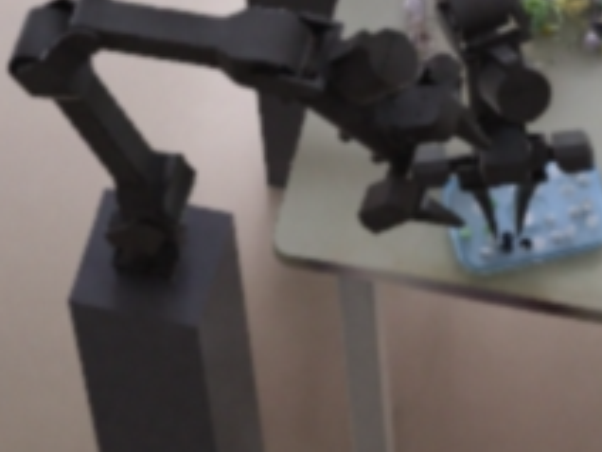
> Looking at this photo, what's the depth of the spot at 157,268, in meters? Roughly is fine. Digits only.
4.5
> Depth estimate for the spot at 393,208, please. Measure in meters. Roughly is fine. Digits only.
4.1
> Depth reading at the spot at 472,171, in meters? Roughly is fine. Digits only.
4.4
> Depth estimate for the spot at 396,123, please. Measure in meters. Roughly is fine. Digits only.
4.1
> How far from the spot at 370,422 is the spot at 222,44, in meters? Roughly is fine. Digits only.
0.9
